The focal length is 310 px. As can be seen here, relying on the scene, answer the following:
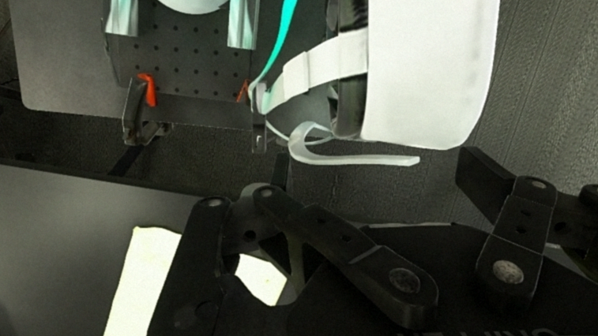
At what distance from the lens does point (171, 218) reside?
614 mm

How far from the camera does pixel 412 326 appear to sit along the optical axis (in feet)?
0.214

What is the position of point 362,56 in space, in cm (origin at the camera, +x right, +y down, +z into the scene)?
(4.3, -7.8, 21.0)

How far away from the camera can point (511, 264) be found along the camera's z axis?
0.246ft

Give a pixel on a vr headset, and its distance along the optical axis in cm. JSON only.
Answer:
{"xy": [399, 91], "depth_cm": 21.1}

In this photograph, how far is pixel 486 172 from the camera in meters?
0.133

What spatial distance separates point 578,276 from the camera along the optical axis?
0.261ft

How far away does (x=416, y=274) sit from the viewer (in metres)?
0.070

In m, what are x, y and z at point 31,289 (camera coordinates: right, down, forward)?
(-0.571, 0.255, 0.674)

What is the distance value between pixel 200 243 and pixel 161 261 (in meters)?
0.623

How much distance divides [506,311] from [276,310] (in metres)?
0.052

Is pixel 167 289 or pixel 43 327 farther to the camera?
pixel 43 327

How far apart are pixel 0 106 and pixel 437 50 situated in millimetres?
1224

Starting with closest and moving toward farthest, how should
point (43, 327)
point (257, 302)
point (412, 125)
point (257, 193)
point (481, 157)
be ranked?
1. point (257, 302)
2. point (257, 193)
3. point (481, 157)
4. point (412, 125)
5. point (43, 327)

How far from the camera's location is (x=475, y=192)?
14.3cm

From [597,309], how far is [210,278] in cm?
9.0

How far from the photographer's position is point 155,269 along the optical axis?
2.104 ft

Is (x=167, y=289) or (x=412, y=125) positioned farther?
(x=412, y=125)
